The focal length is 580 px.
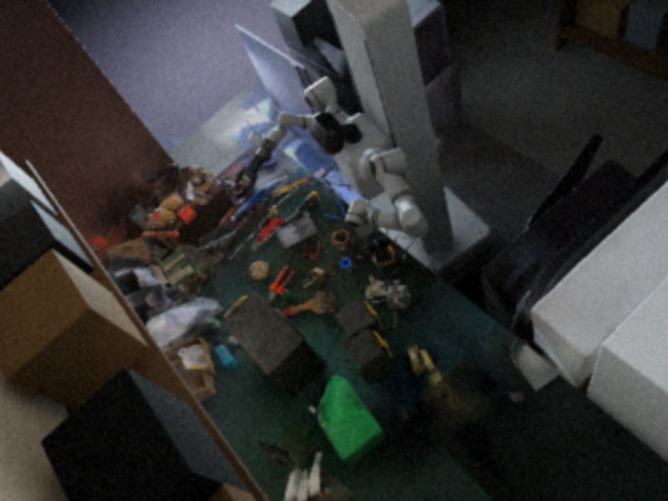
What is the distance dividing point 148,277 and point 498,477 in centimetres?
149.9

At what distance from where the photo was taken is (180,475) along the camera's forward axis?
93.4 cm

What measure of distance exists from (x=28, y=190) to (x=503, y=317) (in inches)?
69.30

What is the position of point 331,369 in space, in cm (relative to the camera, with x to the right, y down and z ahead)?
(-1.0, 42.6, 207.9)

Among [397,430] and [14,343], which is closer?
[14,343]

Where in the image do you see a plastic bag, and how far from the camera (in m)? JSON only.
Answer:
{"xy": [192, 319], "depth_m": 2.254}

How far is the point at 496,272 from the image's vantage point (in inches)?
86.04

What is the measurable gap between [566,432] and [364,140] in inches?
45.52

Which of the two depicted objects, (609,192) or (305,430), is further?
(609,192)

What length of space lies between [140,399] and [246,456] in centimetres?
107.7

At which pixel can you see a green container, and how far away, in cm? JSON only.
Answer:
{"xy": [341, 399], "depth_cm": 189.8}

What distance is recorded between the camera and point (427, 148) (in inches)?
86.87

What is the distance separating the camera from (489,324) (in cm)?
200.8

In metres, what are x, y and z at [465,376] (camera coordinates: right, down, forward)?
(0.434, 0.417, 1.941)

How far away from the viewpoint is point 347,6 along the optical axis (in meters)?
1.709

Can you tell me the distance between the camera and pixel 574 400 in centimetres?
181.6

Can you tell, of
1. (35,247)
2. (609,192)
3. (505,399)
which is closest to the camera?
(35,247)

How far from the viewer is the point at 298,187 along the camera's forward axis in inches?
98.55

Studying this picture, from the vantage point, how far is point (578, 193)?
226.9 cm
